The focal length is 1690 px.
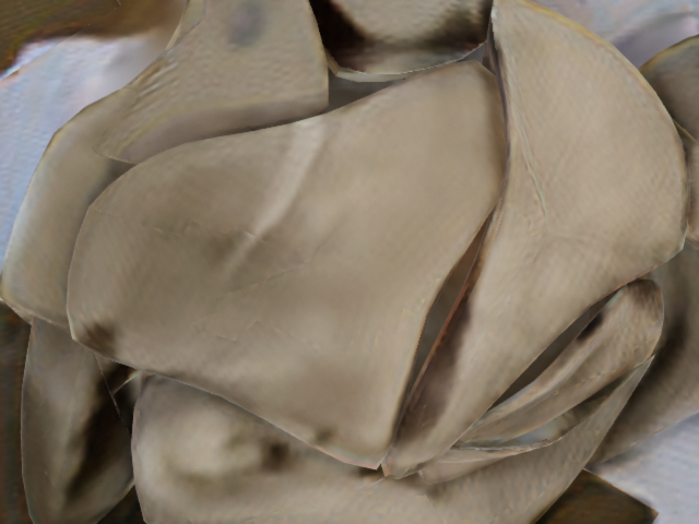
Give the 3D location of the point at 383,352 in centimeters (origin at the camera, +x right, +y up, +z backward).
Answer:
(0.7, -1.9, -35.6)

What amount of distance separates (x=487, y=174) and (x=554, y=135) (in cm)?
2.8

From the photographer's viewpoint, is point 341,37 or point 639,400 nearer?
point 341,37

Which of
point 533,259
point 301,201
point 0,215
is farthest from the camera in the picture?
point 0,215

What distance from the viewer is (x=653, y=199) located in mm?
400

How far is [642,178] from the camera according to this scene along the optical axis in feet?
1.297

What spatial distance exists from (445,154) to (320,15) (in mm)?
58

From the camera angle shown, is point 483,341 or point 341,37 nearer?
point 483,341

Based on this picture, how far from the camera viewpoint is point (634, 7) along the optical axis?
1.673ft

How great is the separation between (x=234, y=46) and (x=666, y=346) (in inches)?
5.49

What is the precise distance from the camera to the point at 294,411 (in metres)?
0.360

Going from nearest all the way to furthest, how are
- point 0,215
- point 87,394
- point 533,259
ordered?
point 533,259 → point 87,394 → point 0,215

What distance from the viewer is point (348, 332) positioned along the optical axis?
354 mm

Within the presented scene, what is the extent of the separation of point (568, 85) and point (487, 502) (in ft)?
0.333

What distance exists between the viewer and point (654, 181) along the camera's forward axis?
0.399 metres

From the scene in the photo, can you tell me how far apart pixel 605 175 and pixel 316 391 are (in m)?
0.087

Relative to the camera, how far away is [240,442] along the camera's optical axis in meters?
0.382

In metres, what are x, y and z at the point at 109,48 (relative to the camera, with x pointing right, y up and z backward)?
(-0.072, 0.064, -0.507)

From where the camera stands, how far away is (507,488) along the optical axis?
0.411 meters

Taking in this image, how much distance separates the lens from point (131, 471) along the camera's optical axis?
0.435 metres

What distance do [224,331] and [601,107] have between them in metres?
0.107

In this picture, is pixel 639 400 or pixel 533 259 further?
pixel 639 400

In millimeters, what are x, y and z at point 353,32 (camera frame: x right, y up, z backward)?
(1, 54, -396)
